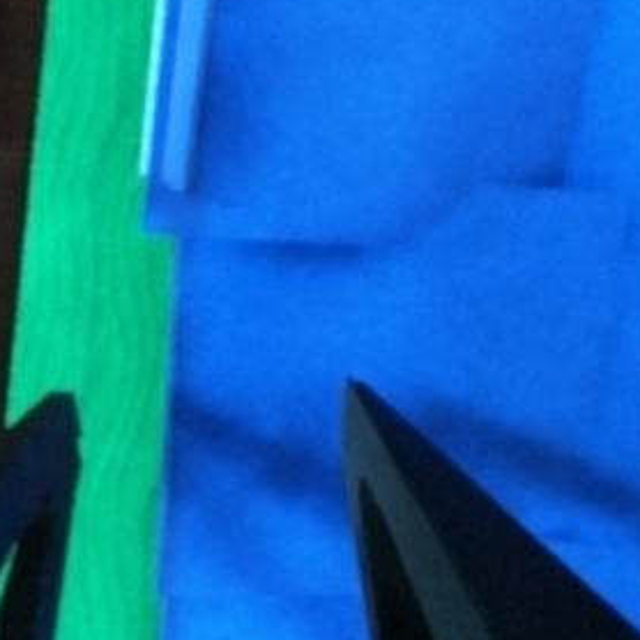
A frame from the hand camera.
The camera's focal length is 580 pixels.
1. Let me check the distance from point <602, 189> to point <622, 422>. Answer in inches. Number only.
1.7
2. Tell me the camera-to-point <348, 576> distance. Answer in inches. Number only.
4.8
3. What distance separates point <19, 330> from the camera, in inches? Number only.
5.4
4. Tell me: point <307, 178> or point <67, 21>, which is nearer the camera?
point <307, 178>
